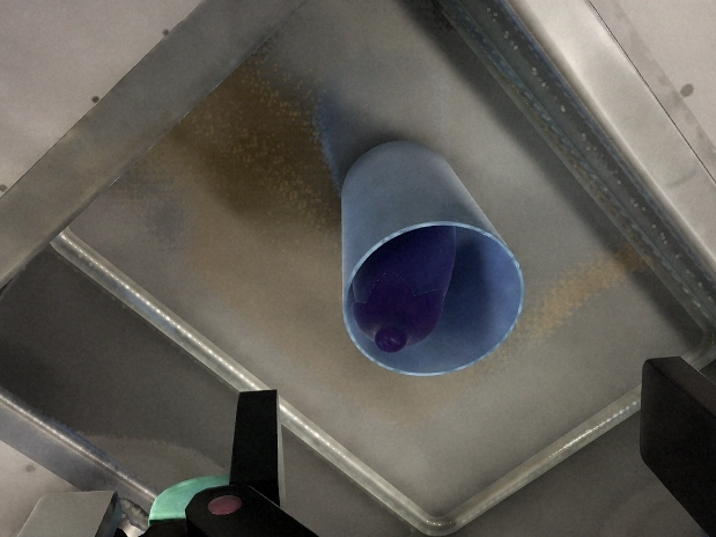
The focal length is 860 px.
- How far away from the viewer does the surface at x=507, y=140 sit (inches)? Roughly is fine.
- 11 in
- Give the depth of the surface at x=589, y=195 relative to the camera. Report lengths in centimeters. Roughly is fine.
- 29 cm
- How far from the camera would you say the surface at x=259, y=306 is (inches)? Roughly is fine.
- 12 in
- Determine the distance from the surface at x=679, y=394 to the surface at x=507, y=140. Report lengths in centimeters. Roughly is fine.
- 14 cm
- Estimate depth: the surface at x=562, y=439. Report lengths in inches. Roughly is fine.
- 14 in
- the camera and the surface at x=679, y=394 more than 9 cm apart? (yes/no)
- yes
